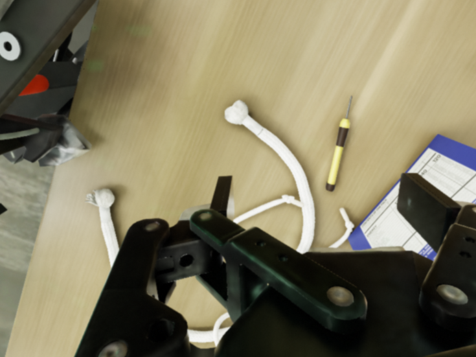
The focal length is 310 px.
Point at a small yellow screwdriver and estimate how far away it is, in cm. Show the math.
Position in the image: (343, 122)
Edges: (329, 191), (351, 95)
Apparent span = sqrt((351 - 329)^2 + (191 - 95)^2) = 98 px
Actual span ≈ 10.7 cm
Distance = focal length * actual span / apparent span = 310 * 10.7 / 98 = 33.8 cm
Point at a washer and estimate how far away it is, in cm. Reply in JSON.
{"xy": [0, 37], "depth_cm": 22.3}
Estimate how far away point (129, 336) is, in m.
0.067
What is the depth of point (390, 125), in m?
0.340
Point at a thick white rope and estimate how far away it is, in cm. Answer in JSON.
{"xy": [241, 112], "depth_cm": 31.6}
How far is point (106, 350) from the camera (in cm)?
6.4
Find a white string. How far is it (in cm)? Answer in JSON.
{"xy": [294, 202], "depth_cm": 35.0}
